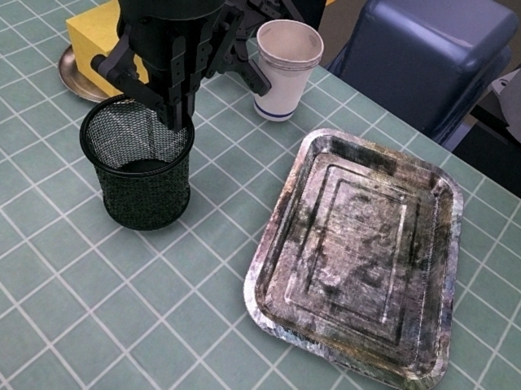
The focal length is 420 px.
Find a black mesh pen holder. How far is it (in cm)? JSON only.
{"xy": [146, 204], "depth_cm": 36.2}
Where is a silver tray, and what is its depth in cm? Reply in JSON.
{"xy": [343, 187], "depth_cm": 47.2}
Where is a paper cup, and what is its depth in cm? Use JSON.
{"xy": [289, 34], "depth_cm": 47.9}
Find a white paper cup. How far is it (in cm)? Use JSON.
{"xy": [273, 105], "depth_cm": 49.1}
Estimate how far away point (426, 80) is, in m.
0.655
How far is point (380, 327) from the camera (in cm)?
38.6
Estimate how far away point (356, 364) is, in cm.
34.9
